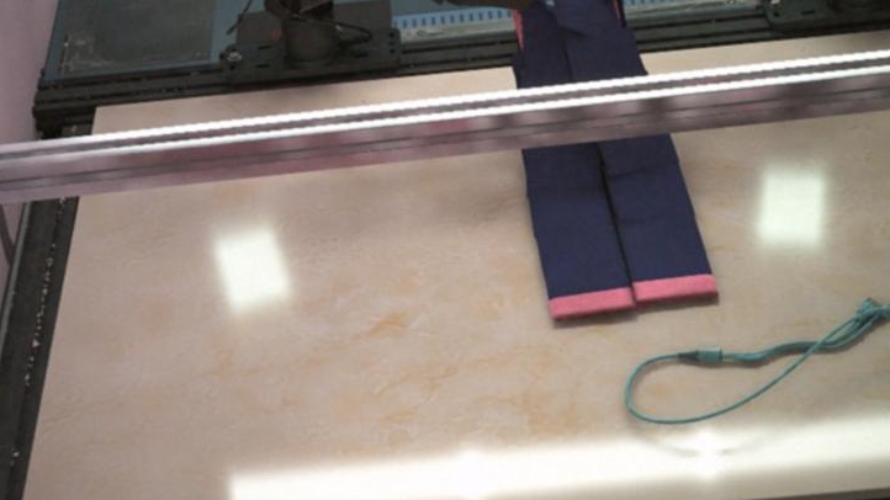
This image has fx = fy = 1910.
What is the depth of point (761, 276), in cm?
178.5
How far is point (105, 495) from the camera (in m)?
1.630
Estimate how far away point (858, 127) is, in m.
1.963
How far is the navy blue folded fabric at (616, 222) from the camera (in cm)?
187.5
